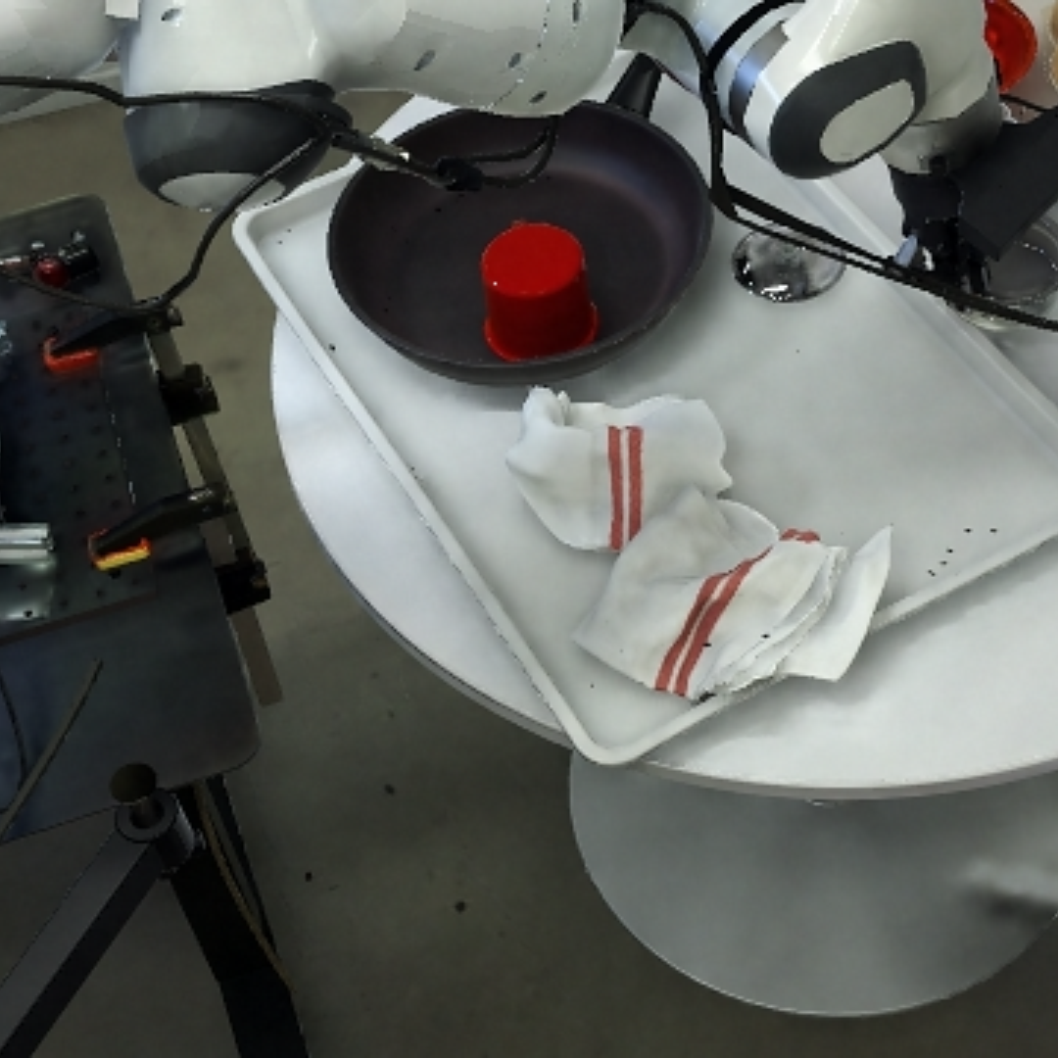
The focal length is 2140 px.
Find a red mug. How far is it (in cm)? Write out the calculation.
Pixel: (530, 315)
Edge pixels: (485, 292), (587, 287)
Apparent size = sqrt((587 - 485)^2 + (292 - 287)^2) = 102 px
Physical size: about 7.9 cm
Distance = focal length * physical size / apparent size = 2140 * 7.9 / 102 = 165.7 cm
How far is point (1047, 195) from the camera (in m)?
1.399
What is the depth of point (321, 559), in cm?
254.9
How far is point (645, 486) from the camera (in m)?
1.562
